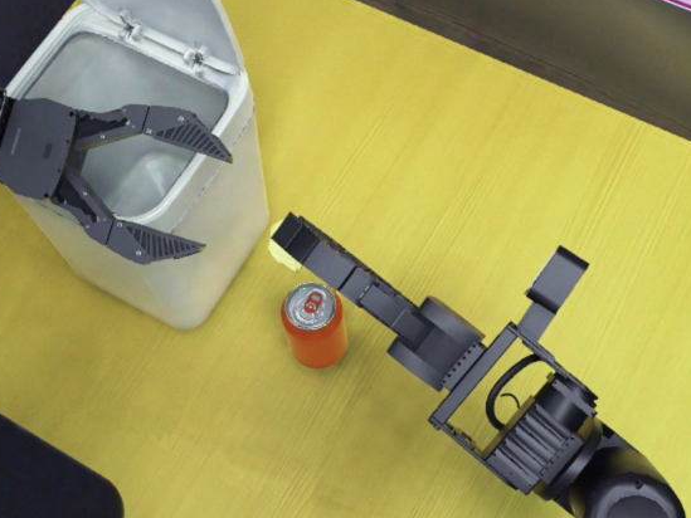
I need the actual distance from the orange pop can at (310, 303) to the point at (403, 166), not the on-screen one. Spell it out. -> twenty-seven centimetres
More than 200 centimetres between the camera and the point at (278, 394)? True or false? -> false
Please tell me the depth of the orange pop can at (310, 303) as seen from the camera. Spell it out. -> one hundred nineteen centimetres
